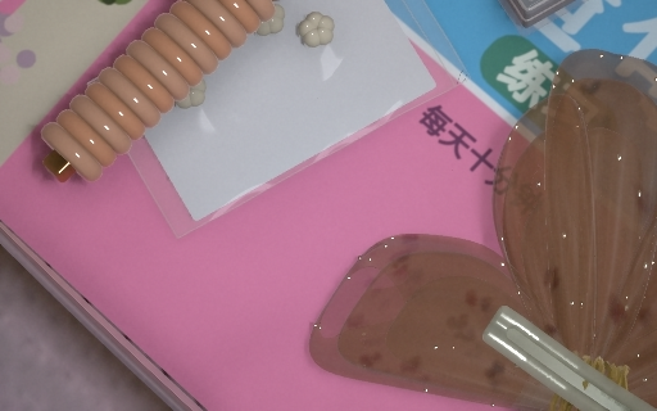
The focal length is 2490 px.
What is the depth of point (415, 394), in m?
0.553
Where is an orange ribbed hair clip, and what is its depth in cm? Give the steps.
Position in the image: (184, 61)
Edges: (127, 47), (177, 101)
Size in the image = √((177 - 127)² + (101 - 47)²) = 74 px
True size ≈ 1.6 cm
Depth = focal length · true size / size in the image = 2490 · 1.6 / 74 = 53.8 cm
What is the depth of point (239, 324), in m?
0.559
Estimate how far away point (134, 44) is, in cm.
55.8
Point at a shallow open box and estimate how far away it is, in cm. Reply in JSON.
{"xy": [8, 239], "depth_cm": 53.2}
